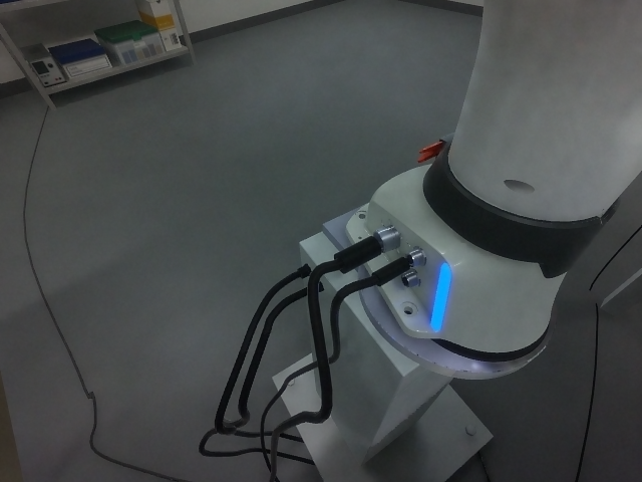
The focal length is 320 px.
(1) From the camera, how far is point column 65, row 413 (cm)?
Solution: 86.1cm
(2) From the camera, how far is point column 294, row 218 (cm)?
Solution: 133.3cm
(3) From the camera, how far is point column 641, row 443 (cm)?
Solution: 78.4cm
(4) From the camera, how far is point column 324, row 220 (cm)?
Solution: 132.1cm
